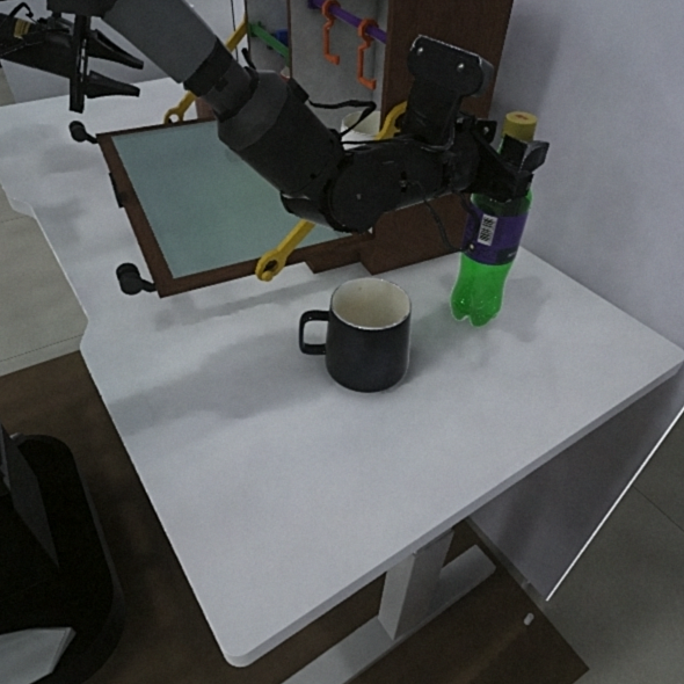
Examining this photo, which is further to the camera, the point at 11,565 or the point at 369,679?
the point at 369,679

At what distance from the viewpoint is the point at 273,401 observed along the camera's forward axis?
574 millimetres

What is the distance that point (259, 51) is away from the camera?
925 millimetres

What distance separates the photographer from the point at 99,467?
1.32 metres

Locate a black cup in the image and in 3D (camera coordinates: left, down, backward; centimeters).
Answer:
(363, 356), at (-2.1, 1.5, -54.7)

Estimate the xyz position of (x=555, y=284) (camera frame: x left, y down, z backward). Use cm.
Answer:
(-28.7, -7.7, -73.6)

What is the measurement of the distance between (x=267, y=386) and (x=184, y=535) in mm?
179

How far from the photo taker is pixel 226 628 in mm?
410

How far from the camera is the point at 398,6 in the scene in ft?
1.72

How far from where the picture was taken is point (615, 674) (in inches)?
40.21

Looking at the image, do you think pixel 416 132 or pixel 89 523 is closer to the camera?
pixel 416 132

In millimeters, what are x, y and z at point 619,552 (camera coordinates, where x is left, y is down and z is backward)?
(-610, 462, -1197)

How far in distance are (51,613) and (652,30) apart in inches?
45.54

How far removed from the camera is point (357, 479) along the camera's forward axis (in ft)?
1.67

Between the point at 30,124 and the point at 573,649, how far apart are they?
4.791 ft

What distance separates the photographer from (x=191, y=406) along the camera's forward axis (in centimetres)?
56.6

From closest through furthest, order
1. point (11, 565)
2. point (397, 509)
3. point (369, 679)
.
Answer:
1. point (397, 509)
2. point (11, 565)
3. point (369, 679)

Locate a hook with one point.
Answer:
(361, 50)

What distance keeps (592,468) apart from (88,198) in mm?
896
